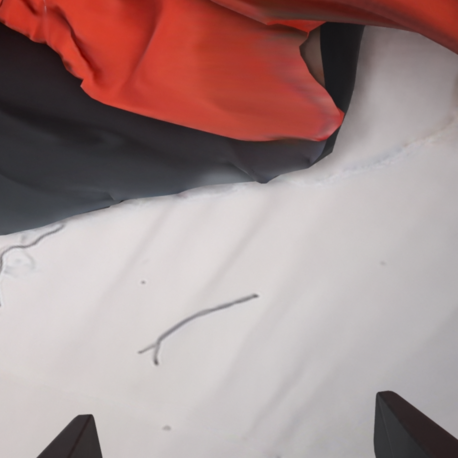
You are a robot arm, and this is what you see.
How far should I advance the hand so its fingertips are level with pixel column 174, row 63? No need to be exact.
Around 6 cm forward.
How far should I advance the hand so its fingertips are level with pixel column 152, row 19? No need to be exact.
Around 7 cm forward.
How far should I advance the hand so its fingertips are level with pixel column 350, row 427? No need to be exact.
Around 9 cm forward.
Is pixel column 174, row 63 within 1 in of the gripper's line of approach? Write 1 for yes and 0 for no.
0
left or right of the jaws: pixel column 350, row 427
right
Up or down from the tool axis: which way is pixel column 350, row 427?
The gripper should go down.
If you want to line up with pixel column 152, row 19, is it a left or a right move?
Easy: left.
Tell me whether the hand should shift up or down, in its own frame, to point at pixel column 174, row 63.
You'd move up.
